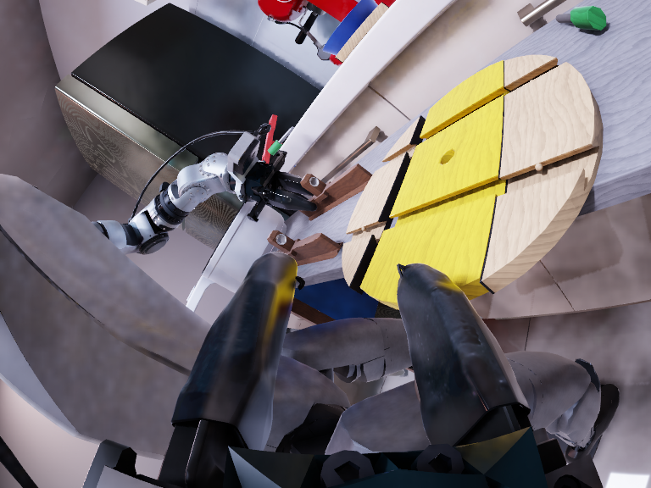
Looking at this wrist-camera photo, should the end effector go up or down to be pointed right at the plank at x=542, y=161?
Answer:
up
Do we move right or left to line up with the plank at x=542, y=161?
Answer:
right
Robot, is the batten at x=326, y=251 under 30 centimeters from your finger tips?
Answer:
yes
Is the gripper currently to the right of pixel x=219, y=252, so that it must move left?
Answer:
yes
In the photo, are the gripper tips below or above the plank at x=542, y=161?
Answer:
below
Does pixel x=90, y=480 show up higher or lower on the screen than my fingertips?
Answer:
lower
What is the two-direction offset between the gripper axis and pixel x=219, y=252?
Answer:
19.6 centimeters left and 19.1 centimeters down
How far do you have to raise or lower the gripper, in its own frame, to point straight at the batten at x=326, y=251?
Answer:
8.4 centimeters down
